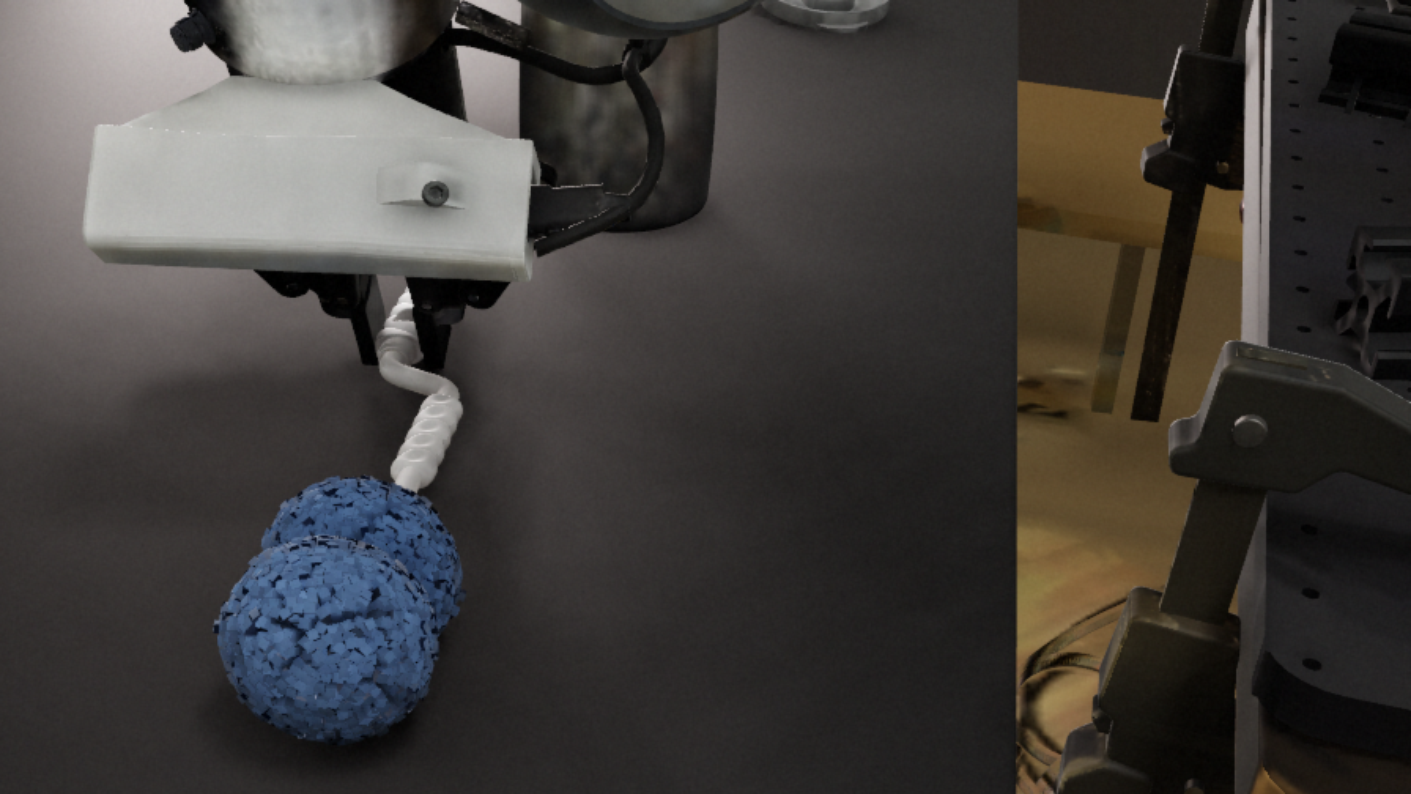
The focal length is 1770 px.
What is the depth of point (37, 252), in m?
0.81
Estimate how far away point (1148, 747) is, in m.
0.49
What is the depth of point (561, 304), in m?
0.78
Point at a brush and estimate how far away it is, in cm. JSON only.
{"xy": [331, 577], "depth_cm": 48.5}
